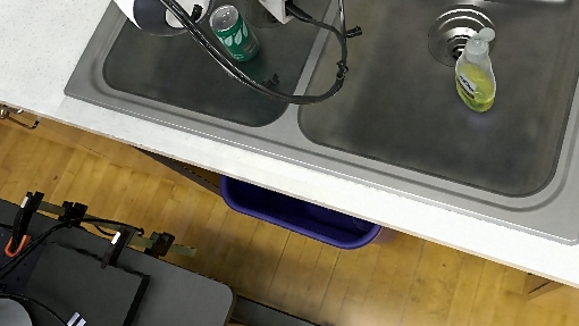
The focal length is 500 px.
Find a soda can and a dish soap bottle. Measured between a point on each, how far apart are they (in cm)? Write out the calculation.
Soda can: pixel (232, 27), depth ≈ 86.0 cm
Dish soap bottle: pixel (473, 80), depth ≈ 73.0 cm
Offset across the image ≈ 39.6 cm
Depth offset = 86.0 − 73.0 = 13.0 cm
Total distance = √(offset across the image² + depth offset²) = √(39.6² + 13.0²) = 41.7 cm
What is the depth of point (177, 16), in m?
0.416
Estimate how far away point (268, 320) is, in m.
1.412
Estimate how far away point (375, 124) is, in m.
0.842
